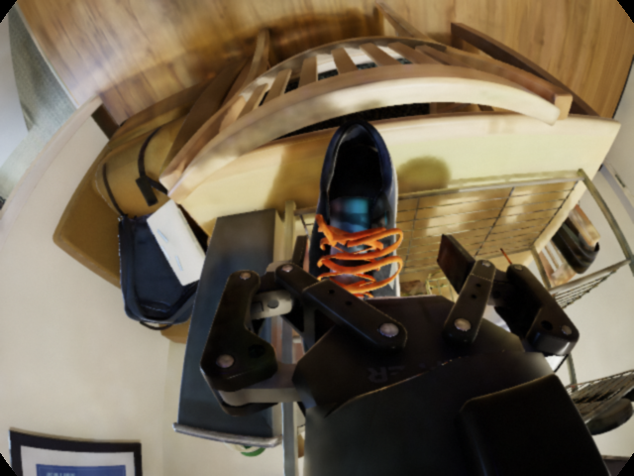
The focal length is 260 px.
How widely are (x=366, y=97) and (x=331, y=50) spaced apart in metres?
0.303

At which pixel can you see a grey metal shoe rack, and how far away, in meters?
(547,285), 0.501 meters

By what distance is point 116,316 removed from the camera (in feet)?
2.905

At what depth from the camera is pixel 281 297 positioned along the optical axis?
0.377 feet

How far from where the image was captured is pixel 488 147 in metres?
0.333

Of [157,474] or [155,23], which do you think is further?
[157,474]

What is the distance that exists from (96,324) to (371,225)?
1146mm

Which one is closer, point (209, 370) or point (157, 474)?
point (209, 370)

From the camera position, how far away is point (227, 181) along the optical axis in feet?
1.271

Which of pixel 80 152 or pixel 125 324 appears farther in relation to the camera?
pixel 125 324

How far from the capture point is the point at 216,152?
222 mm

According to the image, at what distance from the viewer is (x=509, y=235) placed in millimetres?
545

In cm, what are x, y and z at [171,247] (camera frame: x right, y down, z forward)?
(-53.7, 3.5, 87.6)

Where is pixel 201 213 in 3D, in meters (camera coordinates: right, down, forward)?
(-0.209, -0.044, 0.446)

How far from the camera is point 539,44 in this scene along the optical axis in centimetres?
64.8

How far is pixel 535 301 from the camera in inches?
3.38

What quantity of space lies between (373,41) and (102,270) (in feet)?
3.636

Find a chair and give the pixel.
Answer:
[446,76]

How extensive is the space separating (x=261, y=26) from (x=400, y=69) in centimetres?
86.9
